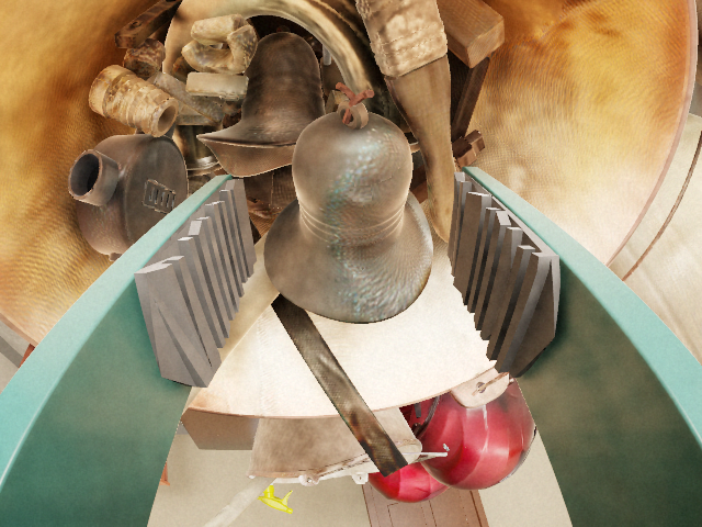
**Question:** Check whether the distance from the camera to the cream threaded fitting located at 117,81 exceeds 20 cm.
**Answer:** No.

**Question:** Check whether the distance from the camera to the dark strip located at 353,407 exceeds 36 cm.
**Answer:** No.

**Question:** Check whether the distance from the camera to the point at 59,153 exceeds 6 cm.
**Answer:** Yes.

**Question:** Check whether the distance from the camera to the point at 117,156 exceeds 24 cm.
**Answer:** No.

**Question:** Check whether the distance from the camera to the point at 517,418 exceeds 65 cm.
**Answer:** No.

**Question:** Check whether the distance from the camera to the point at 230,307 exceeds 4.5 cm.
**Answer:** Yes.

